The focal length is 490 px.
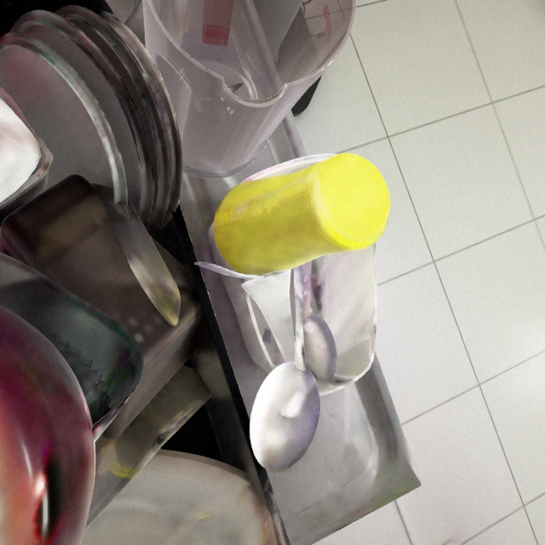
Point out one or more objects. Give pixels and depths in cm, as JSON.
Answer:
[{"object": "yellow cup", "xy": [273, 215], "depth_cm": 31.8}, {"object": "spoon", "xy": [274, 422], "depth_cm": 37.7}]

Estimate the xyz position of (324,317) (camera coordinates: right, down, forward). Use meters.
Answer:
(0.056, 0.048, 0.524)

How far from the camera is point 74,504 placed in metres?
0.162

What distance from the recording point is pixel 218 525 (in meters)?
0.431

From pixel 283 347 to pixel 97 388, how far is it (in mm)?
263

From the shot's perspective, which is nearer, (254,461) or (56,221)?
(56,221)

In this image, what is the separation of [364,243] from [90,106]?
0.211 meters

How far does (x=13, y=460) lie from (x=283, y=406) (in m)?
0.264

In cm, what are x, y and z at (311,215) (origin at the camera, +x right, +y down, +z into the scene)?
(2.3, -3.3, 28.2)

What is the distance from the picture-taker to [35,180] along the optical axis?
0.315 m

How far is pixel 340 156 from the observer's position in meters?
0.287

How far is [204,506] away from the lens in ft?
1.435

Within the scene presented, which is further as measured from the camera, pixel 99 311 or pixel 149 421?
pixel 149 421

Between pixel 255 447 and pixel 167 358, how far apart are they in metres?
0.094

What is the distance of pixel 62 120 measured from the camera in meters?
0.377

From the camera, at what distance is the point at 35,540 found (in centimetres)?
14.0

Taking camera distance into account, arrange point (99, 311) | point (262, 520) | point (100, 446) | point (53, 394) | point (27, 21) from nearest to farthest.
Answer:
point (53, 394) → point (99, 311) → point (27, 21) → point (262, 520) → point (100, 446)

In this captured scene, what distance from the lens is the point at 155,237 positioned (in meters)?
0.466
